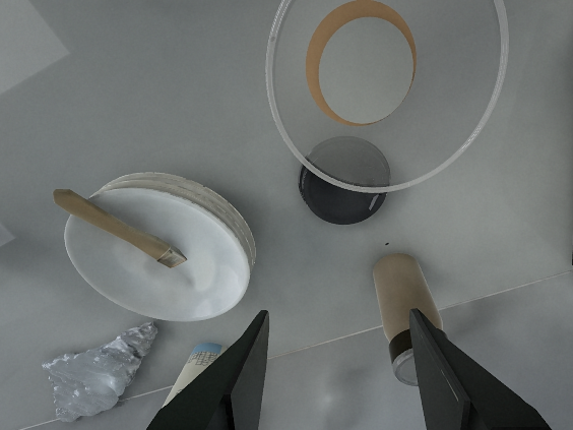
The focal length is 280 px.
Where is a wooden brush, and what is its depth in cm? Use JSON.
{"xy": [88, 212], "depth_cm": 21.8}
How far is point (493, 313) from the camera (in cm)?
34.4
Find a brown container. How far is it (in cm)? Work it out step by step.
Location: (397, 298)
Endpoints: (378, 300), (429, 289)
Size in the image = sqrt((429 - 378)^2 + (300 - 289)^2) = 52 px
Real size ≈ 5.4 cm
Depth = focal length * real size / size in the image = 280 * 5.4 / 52 = 29.1 cm
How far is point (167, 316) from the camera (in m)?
0.291
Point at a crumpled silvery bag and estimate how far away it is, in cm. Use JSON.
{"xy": [94, 385], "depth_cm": 44.9}
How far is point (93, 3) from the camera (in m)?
0.200
